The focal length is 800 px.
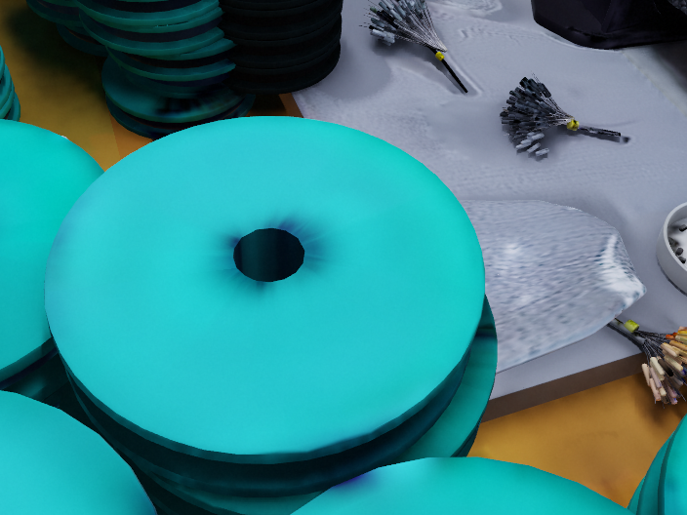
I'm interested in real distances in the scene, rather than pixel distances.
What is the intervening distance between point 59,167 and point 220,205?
0.051 metres

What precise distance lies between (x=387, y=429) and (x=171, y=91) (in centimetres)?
30.9

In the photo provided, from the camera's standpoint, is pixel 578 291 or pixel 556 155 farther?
pixel 556 155

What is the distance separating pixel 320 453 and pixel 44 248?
80 millimetres

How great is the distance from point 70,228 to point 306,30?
0.259 meters

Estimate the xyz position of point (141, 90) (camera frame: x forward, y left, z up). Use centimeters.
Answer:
(40.7, 10.2, 8.5)

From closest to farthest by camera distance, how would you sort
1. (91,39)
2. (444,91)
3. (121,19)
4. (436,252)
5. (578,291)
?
(436,252) < (578,291) < (121,19) < (444,91) < (91,39)

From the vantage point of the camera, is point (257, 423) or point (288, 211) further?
point (288, 211)

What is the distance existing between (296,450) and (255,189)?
0.184 ft

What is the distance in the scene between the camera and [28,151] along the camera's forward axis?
185 millimetres

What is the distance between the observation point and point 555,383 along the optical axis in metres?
0.307

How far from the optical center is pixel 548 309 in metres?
0.312

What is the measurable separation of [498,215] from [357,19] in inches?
6.59

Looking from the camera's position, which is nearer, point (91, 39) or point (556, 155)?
point (556, 155)

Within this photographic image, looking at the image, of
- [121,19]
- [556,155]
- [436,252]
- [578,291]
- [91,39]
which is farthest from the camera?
[91,39]

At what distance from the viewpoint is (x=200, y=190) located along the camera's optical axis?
156 millimetres

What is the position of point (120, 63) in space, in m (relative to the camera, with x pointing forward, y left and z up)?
(0.391, 0.108, 0.094)

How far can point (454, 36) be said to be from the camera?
0.448 m

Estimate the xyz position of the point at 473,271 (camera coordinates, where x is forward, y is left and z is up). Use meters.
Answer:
(0.146, -0.024, -0.003)

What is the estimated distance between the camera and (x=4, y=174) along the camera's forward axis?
0.592 feet

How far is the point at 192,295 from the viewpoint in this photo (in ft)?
0.457

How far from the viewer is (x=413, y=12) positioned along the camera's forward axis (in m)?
0.432

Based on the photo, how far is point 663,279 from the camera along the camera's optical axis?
33.9 centimetres
